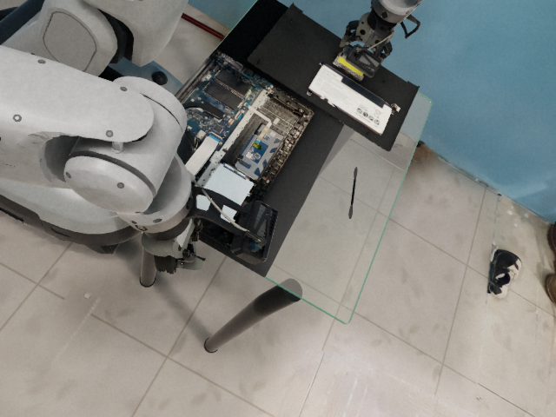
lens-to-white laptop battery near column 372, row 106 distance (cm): 98
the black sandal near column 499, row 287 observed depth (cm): 182
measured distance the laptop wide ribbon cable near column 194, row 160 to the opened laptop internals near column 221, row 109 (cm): 13
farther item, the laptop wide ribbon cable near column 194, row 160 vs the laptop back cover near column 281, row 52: laptop back cover
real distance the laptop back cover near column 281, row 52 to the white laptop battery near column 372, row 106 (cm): 24
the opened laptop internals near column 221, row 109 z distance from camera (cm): 84
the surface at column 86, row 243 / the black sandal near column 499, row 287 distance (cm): 161
